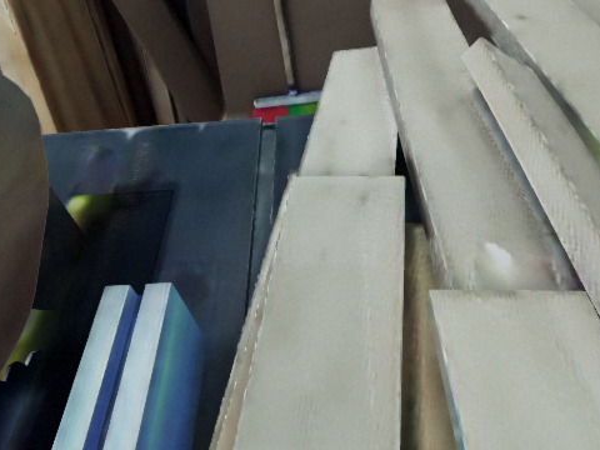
[request] How far away does the aluminium rip fence seen at (129, 334) sit from the point where this was shot in mm?
[reply] 190 mm
[request] Less than 500 mm from the camera: is that where point (90, 264) is? Reply YES or NO.
[reply] YES
[request] Would you say the narrow pale board seen at (558, 158) sits under 100 mm away from the camera? Reply YES or NO.
[reply] NO
[request] Which is further into the scene, point (580, 160) or point (265, 93)?
[reply] point (265, 93)
[request] Judging by depth only, is point (5, 60) nearer to the viewer than point (120, 220)? Reply YES or NO.
[reply] NO
